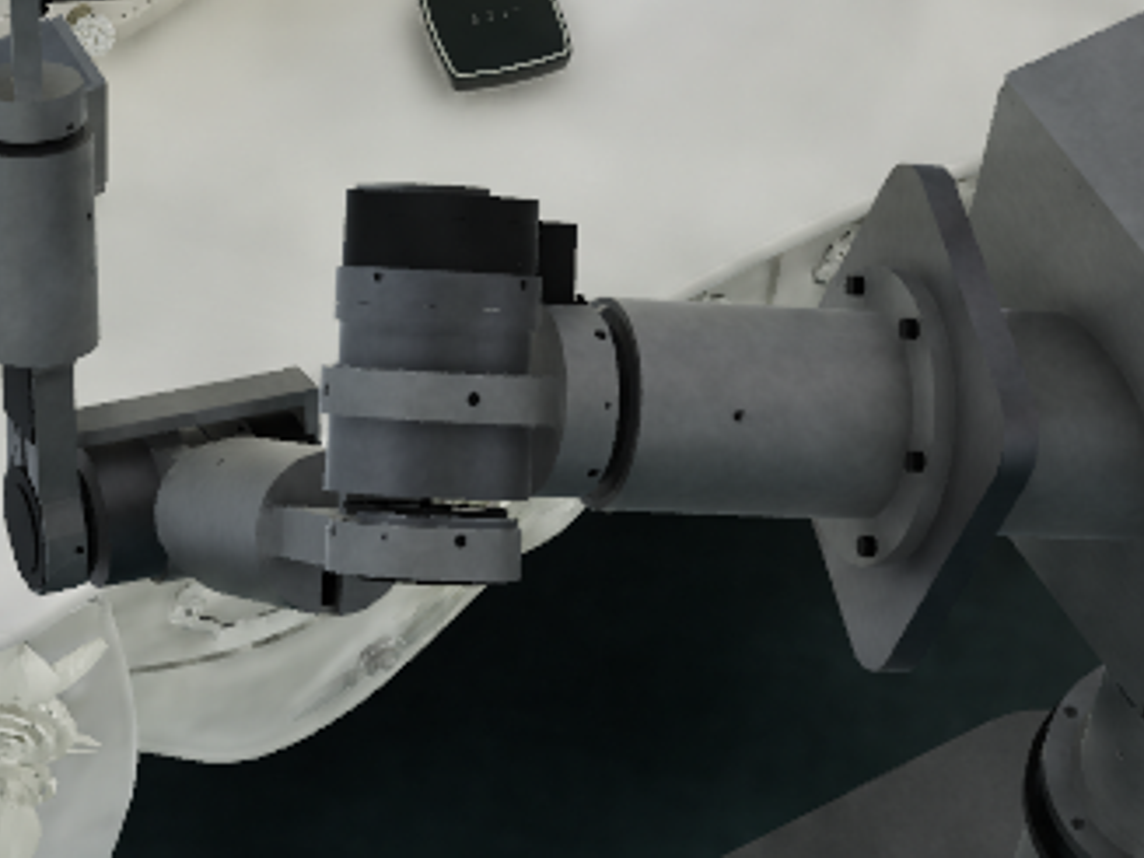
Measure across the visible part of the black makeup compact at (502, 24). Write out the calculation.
Real size ≈ 7.0 cm
Edge pixels: (431, 42), (559, 10)
Size in pixels = √((559 − 431)² + (42 − 10)²) = 132 px
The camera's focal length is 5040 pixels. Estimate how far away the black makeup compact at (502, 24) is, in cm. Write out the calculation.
Depth = focal length × real size ÷ size in pixels = 5040 × 7.0 ÷ 132 = 267.3 cm
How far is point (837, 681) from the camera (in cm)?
327.7
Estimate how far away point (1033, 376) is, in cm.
196.3
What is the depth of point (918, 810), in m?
2.855
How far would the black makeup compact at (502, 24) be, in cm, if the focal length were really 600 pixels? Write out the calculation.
Depth = focal length × real size ÷ size in pixels = 600 × 7.0 ÷ 132 = 31.8 cm
